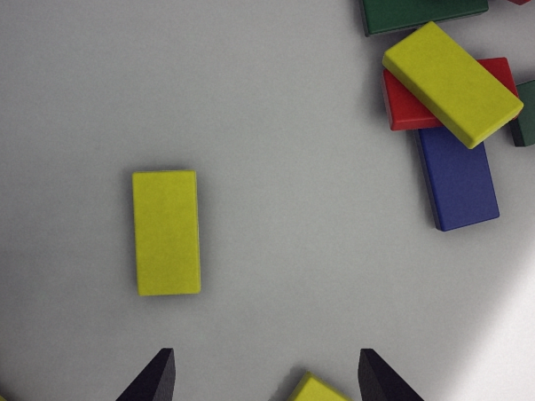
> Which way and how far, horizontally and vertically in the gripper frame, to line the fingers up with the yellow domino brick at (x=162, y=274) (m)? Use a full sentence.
Aligning the claw with the yellow domino brick at (x=162, y=274) in the gripper's own frame takes 0.034 m left and 0.019 m down.
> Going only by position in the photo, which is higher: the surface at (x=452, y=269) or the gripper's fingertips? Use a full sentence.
In the photo, the surface at (x=452, y=269) appears higher than the gripper's fingertips.
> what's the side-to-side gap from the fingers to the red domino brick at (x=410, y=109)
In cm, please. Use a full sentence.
The side offset from the fingertips to the red domino brick at (x=410, y=109) works out to 4.9 cm right.
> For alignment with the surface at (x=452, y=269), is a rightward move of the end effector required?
yes
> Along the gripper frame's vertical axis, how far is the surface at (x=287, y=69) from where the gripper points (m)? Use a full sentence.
In gripper coordinates, the vertical correction needed to align with the surface at (x=287, y=69) is 0.039 m up.
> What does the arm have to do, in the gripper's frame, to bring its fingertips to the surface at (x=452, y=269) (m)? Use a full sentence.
Measured from the fingertips in the gripper's frame, the surface at (x=452, y=269) lies 0.069 m right, 0.026 m down and 0.067 m forward.
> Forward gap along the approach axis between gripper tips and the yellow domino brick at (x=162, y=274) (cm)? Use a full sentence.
Depth-wise, along the approach, the yellow domino brick at (x=162, y=274) lies in front of the fingers by 5.6 cm.
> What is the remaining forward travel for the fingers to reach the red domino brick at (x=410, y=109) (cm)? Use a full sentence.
Looking down the gripper's axis, the fingertips are behind the red domino brick at (x=410, y=109) by 7.8 cm.
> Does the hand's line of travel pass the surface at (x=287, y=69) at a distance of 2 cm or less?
no
